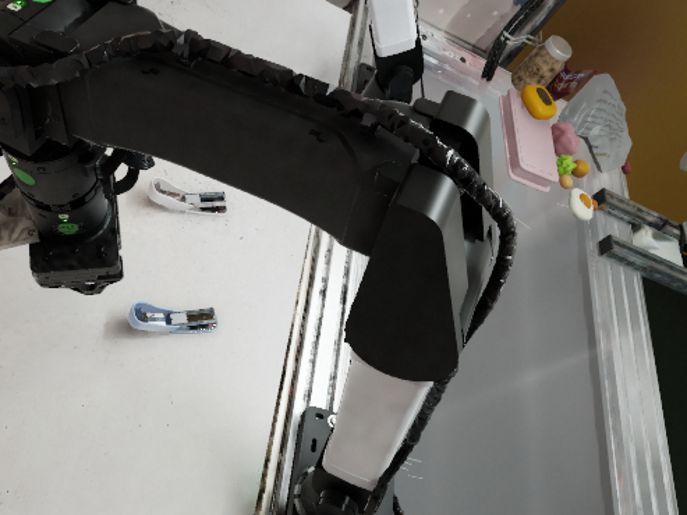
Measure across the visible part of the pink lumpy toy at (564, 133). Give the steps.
Actual size ≈ 6.0 cm
Edges: (563, 122), (568, 155)
Size in the image = sqrt((568 - 563)^2 + (155 - 122)^2) = 33 px
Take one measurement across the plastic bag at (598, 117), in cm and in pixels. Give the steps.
Actual size ≈ 15.0 cm
Edges: (578, 92), (628, 152)
Size in the image = sqrt((628 - 578)^2 + (152 - 92)^2) = 78 px
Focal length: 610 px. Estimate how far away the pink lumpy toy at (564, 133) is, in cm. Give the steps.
Distance = focal length * actual size / size in the image = 610 * 6.0 / 33 = 110.9 cm
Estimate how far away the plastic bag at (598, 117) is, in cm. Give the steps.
Distance = focal length * actual size / size in the image = 610 * 15.0 / 78 = 117.3 cm
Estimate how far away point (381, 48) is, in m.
0.806
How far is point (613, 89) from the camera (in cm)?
112.8
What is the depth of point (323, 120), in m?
0.284
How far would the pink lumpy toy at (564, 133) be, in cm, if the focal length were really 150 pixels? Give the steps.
Distance = focal length * actual size / size in the image = 150 * 6.0 / 33 = 27.3 cm
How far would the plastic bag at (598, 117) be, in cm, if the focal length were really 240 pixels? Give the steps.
Distance = focal length * actual size / size in the image = 240 * 15.0 / 78 = 46.2 cm
